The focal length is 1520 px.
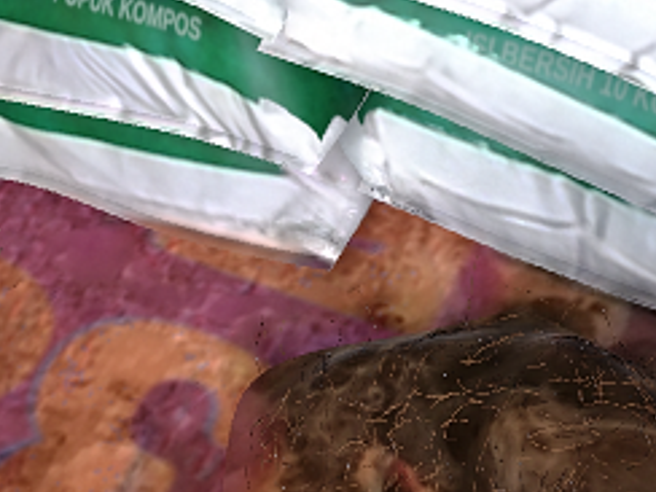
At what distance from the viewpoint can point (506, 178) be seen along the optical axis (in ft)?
2.814

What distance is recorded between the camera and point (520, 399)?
31.00 inches

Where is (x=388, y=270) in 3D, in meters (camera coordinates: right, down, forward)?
(0.036, 0.015, 0.913)

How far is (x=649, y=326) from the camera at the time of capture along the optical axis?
0.857 m

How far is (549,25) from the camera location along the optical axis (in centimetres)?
72.2

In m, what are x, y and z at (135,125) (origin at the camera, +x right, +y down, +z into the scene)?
(-0.115, -0.072, 0.922)

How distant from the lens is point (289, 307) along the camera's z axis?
91.2 cm

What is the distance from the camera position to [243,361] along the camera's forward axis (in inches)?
35.33

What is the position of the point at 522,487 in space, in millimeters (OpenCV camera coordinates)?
(100, 124, 775)

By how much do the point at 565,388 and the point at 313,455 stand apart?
14.9 centimetres

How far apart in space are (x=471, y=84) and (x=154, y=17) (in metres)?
0.184

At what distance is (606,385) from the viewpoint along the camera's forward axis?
0.785m

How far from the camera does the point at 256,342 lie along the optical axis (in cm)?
90.0

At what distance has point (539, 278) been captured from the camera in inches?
34.99
